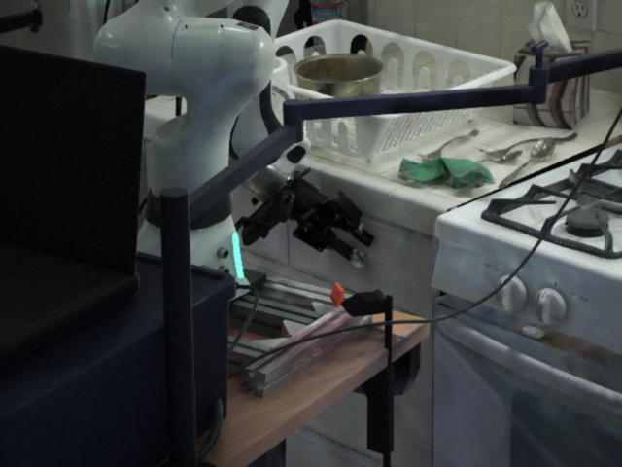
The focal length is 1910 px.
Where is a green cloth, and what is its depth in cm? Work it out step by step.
Location: (408, 171)
Edges: (446, 185), (447, 157)
Apparent size = sqrt((447 - 446)^2 + (185 - 157)^2) = 28 px
Real size ≈ 4.6 cm
Depth = focal length * real size / apparent size = 1910 * 4.6 / 28 = 313.8 cm
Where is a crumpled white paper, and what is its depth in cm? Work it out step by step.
Location: (538, 30)
Edges: (534, 5), (557, 51)
Apparent size = sqrt((557 - 534)^2 + (51 - 5)^2) = 51 px
Real size ≈ 9.0 cm
Depth = focal length * real size / apparent size = 1910 * 9.0 / 51 = 337.1 cm
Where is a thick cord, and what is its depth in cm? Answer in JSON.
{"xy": [212, 437], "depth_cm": 235.9}
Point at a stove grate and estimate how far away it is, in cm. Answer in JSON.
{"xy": [500, 207], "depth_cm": 297.3}
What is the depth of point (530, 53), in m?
3.317
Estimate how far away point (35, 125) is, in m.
2.343
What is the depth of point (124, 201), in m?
2.290
